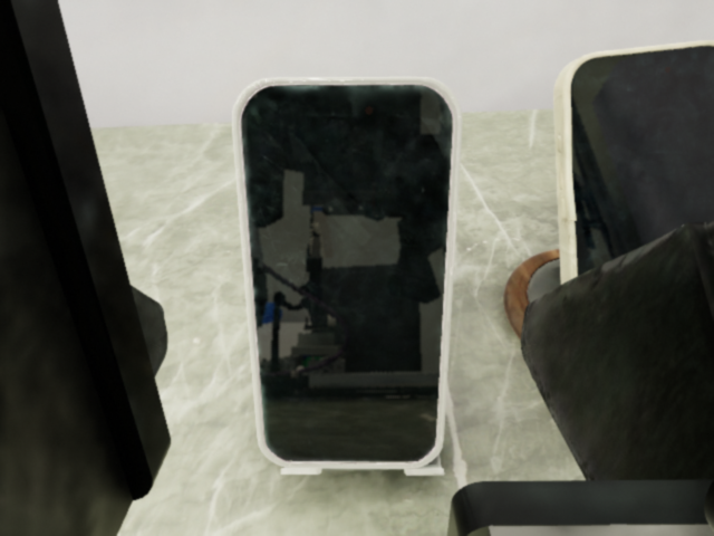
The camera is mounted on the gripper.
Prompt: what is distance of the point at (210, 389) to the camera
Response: about 26.2 cm

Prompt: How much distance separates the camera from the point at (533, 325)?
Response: about 11.5 cm

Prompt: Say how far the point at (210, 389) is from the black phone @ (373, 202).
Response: about 14.6 cm

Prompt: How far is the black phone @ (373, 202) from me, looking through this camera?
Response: about 17.5 cm

